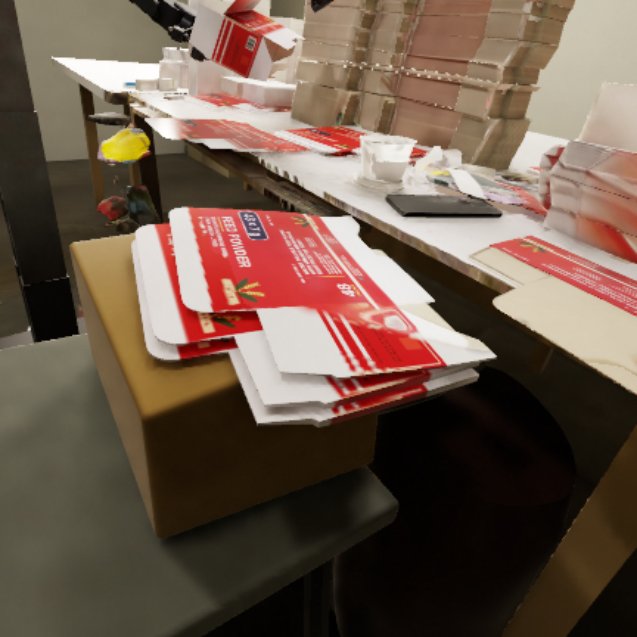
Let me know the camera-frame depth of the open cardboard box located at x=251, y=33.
Approx. 79.7 centimeters
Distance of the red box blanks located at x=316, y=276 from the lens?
Approx. 43.6 centimeters
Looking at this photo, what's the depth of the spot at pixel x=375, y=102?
Approx. 102.4 centimeters
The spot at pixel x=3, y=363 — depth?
Approx. 59.0 centimeters
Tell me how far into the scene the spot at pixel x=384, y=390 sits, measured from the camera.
Approx. 33.4 centimeters
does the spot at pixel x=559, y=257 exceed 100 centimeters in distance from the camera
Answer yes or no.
No
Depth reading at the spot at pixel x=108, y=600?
Approx. 39.0 centimeters
